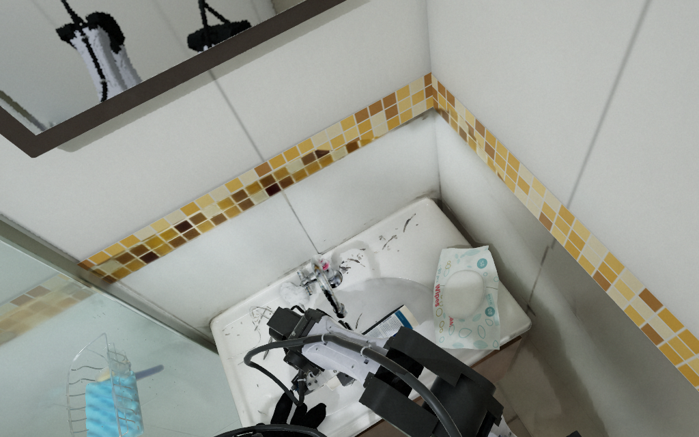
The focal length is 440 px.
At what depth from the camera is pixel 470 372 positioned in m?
0.456

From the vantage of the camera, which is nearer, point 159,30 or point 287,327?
point 159,30

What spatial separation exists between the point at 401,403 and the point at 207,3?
0.450 meters

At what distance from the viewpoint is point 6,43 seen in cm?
39.3

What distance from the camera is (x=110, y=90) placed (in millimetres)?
466

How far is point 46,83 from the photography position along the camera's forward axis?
1.420 feet

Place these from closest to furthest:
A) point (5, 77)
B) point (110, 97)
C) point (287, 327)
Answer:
point (5, 77), point (110, 97), point (287, 327)

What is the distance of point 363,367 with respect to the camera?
0.480 meters

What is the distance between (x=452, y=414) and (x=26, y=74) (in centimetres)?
53.5

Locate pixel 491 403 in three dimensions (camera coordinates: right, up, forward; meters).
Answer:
(0.150, -0.196, 0.461)

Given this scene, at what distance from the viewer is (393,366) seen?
428 mm

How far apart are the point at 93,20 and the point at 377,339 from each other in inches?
17.10

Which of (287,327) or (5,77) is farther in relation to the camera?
(287,327)

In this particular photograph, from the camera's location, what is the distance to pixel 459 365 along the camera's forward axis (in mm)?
456

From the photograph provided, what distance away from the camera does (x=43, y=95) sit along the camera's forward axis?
439mm

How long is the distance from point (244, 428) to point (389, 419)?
0.302m

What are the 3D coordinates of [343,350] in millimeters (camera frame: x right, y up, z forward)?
(-8, -160, 528)

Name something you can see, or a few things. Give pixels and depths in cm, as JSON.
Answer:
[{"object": "chrome tap spout", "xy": [318, 263], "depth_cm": 73.0}]
